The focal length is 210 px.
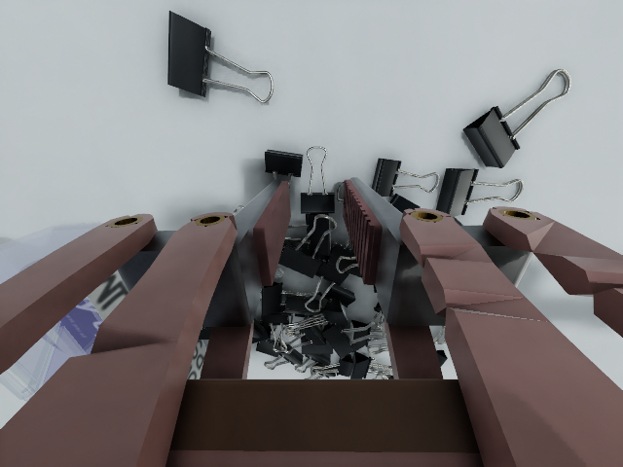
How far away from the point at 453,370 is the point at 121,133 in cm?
29.3

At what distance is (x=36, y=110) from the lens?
4.25 inches

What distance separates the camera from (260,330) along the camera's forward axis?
15.5 centimetres

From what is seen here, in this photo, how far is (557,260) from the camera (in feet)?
0.101

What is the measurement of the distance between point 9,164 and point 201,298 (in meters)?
0.187

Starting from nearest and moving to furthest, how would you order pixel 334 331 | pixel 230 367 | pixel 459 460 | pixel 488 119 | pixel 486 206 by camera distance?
1. pixel 459 460
2. pixel 230 367
3. pixel 488 119
4. pixel 486 206
5. pixel 334 331

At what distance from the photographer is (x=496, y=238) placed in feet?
0.146

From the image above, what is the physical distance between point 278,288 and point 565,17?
188 millimetres

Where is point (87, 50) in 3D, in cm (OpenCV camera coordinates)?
(-10.1, -8.3, 9.7)

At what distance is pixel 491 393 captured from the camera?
15 millimetres

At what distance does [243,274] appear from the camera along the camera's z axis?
0.158 feet

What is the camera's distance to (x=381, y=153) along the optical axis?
113mm

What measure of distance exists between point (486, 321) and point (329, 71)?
114 mm

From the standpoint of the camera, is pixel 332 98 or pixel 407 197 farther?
pixel 407 197

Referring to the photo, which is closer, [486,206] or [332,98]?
[332,98]

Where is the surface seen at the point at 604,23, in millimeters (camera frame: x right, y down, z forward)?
(121, -87, 89)

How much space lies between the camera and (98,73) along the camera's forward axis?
101 mm
